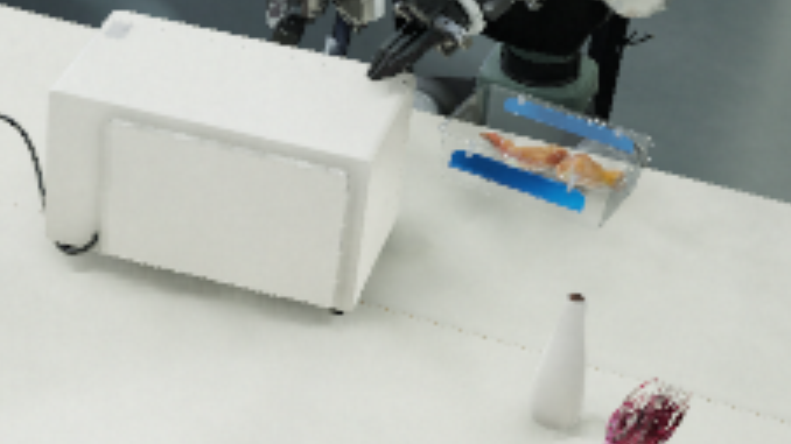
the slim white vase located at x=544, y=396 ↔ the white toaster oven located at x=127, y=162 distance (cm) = 44
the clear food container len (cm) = 21
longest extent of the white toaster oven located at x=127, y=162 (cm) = 35
